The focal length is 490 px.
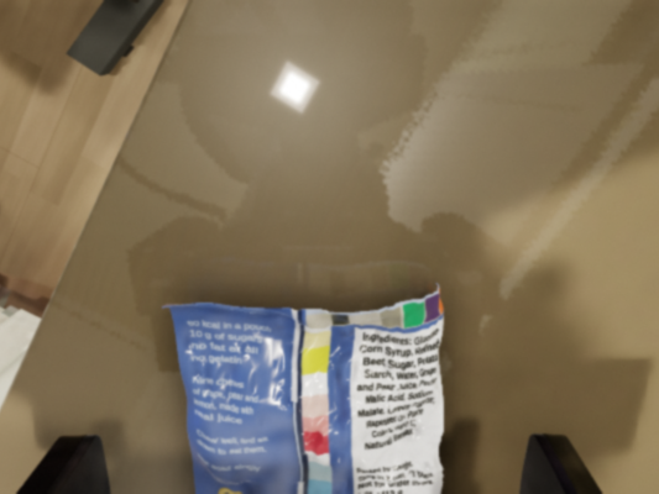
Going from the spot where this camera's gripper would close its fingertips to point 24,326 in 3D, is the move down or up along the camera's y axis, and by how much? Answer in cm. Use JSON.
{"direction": "down", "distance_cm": 11.4}

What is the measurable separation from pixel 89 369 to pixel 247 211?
5.9 cm

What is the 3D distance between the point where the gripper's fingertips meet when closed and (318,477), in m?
0.02

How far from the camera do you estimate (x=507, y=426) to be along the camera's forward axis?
0.13 m

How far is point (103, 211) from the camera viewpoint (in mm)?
110

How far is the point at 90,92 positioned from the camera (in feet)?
3.18

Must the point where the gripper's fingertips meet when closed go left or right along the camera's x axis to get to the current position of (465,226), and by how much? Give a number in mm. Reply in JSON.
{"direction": "right", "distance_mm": 34}

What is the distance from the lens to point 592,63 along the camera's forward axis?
0.333 ft

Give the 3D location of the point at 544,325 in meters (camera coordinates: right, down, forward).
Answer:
(0.052, 0.019, 0.121)

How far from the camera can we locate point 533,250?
0.11 meters

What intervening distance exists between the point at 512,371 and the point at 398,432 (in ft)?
0.11

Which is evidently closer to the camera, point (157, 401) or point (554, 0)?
point (554, 0)

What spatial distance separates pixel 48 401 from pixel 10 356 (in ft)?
3.01

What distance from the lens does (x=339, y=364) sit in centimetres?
11.3

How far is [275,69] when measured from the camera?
3.98 inches

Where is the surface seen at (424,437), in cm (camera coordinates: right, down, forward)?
(2.4, 4.7, 12.2)

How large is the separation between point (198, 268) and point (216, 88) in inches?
1.61

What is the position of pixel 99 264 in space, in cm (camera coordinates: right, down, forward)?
(-5.4, 0.4, 11.5)

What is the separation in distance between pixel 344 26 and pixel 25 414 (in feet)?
0.41

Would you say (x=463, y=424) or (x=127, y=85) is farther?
(x=127, y=85)

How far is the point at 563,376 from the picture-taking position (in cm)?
12.6

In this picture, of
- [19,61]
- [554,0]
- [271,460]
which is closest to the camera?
[554,0]

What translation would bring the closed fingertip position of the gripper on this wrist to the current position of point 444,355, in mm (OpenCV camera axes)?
(32, -14, 9)

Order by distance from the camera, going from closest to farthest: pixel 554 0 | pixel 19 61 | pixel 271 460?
pixel 554 0, pixel 271 460, pixel 19 61

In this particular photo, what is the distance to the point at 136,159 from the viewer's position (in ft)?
0.35

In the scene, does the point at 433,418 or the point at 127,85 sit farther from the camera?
the point at 127,85

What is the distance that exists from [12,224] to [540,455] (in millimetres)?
1205
